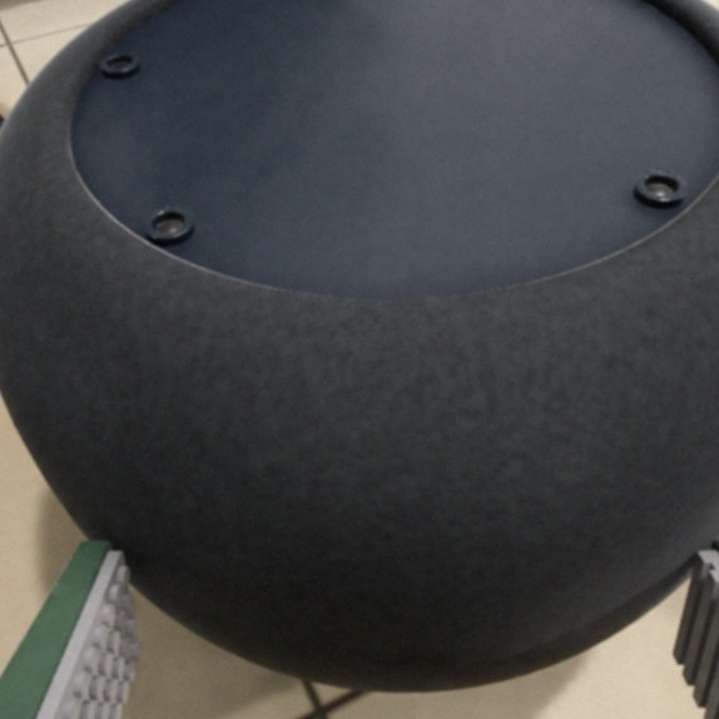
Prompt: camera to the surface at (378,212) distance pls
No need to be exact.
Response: About 11cm.

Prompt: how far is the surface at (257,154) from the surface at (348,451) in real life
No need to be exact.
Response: Around 5cm.

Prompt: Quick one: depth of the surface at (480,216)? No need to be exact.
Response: Roughly 11cm.

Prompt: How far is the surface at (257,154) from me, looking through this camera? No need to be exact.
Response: Its depth is about 12cm.

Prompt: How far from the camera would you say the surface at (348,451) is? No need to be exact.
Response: Maybe 9cm.

